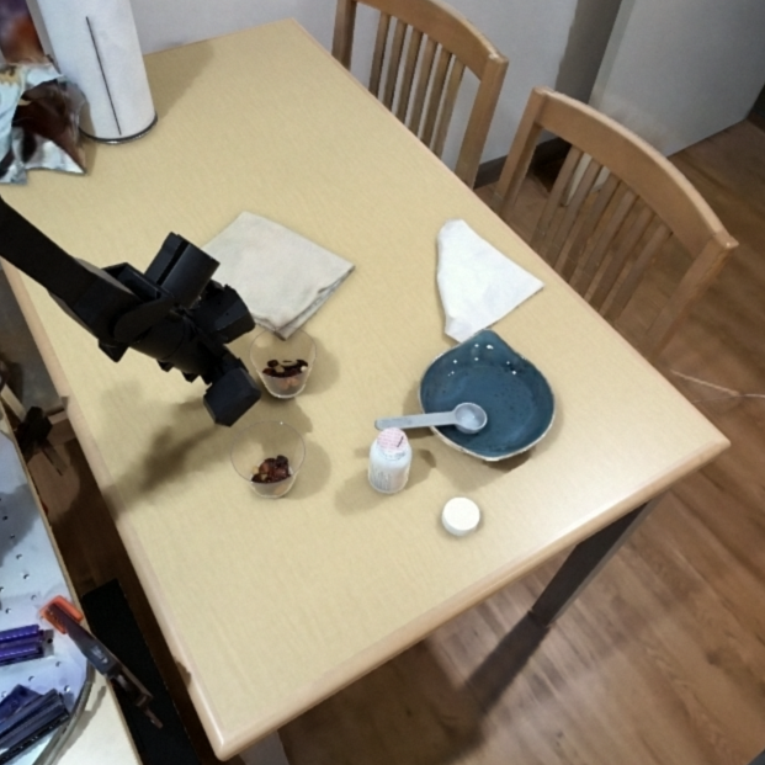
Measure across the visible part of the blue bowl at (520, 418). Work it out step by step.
Real size ≈ 18.1 cm
Opposite edges: (439, 354), (532, 447)
Apparent size = √((532 − 439)² + (447 − 354)²) = 132 px
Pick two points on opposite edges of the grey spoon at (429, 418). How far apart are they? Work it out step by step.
Real size ≈ 14.1 cm
Opposite edges: (382, 418), (486, 418)
Apparent size = 486 − 382 = 104 px
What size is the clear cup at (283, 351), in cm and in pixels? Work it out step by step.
Real size ≈ 9.1 cm
Opposite edges: (268, 389), (293, 326)
Apparent size = √((293 − 268)² + (389 − 326)²) = 68 px
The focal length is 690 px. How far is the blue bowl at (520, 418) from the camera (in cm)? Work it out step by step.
Distance from the camera = focal length × real size ÷ apparent size = 690 × 18.1 ÷ 132 = 94.6 cm
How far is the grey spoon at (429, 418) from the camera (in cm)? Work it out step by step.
Distance from the camera = focal length × real size ÷ apparent size = 690 × 14.1 ÷ 104 = 93.5 cm
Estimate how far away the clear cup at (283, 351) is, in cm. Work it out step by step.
Distance from the camera = focal length × real size ÷ apparent size = 690 × 9.1 ÷ 68 = 92.3 cm
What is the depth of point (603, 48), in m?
2.240
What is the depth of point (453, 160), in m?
2.272
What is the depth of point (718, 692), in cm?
149.2
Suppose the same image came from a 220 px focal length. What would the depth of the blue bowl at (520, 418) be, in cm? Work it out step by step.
Distance from the camera = focal length × real size ÷ apparent size = 220 × 18.1 ÷ 132 = 30.2 cm
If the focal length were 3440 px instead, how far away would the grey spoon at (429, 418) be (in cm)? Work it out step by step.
Distance from the camera = focal length × real size ÷ apparent size = 3440 × 14.1 ÷ 104 = 466.4 cm
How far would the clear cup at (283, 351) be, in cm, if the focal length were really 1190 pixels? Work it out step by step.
Distance from the camera = focal length × real size ÷ apparent size = 1190 × 9.1 ÷ 68 = 159.2 cm
